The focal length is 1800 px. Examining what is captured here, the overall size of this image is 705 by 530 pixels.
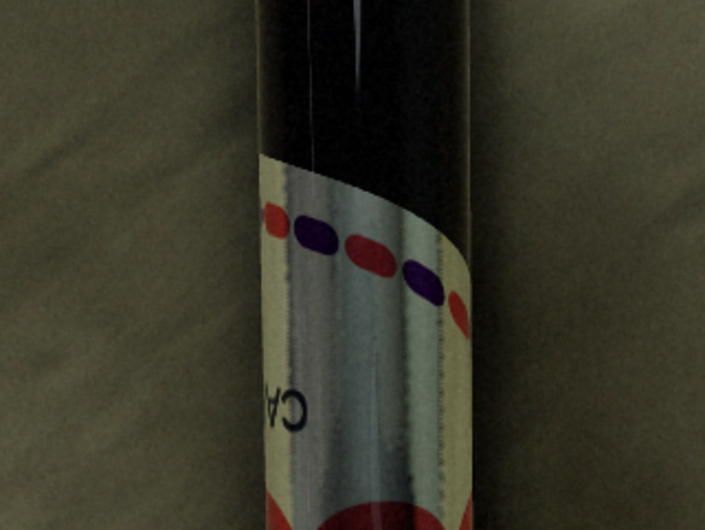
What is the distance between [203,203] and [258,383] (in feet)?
0.048

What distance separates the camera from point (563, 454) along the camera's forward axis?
0.139 meters

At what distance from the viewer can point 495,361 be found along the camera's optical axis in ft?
0.456

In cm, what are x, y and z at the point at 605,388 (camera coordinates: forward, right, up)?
(13.9, 2.0, -1.0)

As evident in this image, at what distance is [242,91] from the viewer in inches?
5.49

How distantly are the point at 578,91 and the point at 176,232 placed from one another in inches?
1.30

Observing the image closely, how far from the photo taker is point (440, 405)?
126 mm

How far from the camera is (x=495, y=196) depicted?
139 mm

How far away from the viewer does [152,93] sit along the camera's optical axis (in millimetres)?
140

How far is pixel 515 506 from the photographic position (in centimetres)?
13.9

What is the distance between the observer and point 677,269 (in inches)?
5.43

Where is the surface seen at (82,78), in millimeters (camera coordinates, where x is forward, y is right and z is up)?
(140, -21, 14)

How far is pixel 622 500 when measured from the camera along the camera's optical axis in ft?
0.456

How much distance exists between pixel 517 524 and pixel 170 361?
30 millimetres

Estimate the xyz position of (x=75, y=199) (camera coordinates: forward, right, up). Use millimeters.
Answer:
(141, -21, 5)
